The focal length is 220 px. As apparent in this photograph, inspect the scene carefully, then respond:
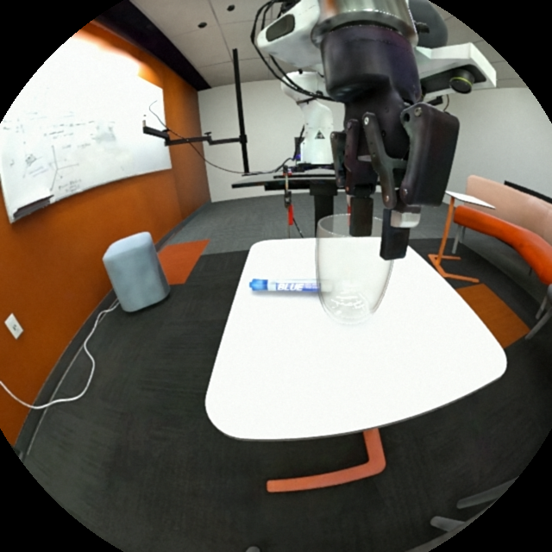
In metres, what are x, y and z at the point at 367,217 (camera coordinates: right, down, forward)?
(0.084, -0.053, 0.182)

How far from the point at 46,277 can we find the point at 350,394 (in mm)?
1547

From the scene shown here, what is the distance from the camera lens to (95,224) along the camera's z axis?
4.049 feet

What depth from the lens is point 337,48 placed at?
3.25 inches

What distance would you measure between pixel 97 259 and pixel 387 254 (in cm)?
184.2

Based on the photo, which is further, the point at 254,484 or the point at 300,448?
the point at 300,448

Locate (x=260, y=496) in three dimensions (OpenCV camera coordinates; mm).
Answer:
(-48, 694, 430)

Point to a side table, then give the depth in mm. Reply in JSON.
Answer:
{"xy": [435, 263], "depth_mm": 1538}

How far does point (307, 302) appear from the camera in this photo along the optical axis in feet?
0.96

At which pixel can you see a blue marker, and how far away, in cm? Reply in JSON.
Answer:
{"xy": [299, 285], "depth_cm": 30.4}

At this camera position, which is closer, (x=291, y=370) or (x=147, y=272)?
(x=291, y=370)

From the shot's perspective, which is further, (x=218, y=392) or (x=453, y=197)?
(x=453, y=197)

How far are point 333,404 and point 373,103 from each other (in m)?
0.24

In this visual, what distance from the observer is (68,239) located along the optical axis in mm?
961

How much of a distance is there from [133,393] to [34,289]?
2.745 feet

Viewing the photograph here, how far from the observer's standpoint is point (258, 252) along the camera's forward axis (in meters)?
0.45

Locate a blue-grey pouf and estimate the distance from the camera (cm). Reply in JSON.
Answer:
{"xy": [141, 272], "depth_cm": 121.3}

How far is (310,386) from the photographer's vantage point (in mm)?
181

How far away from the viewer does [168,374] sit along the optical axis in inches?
34.52

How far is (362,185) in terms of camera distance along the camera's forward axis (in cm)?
17.1
